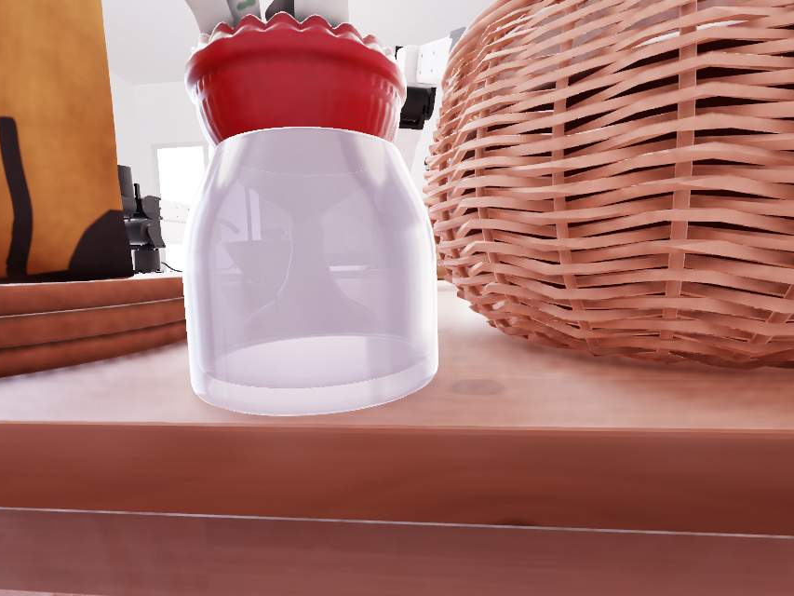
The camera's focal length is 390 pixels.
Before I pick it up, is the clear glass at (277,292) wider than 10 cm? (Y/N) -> N
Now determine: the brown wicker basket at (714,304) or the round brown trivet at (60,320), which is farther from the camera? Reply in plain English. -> The more distant is the round brown trivet.
